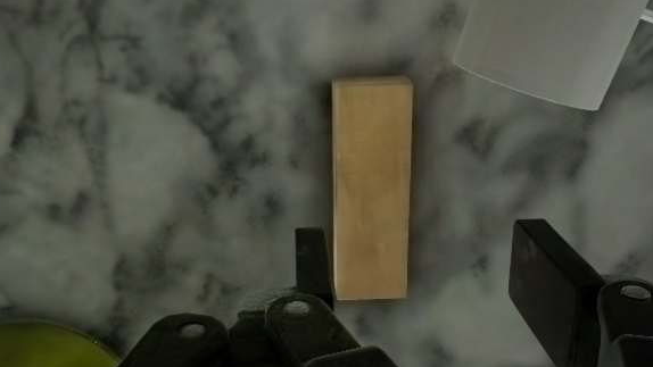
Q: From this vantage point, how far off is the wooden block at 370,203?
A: 228 mm
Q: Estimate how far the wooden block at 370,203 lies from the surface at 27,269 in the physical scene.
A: 127 mm
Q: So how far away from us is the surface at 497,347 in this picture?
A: 266 mm
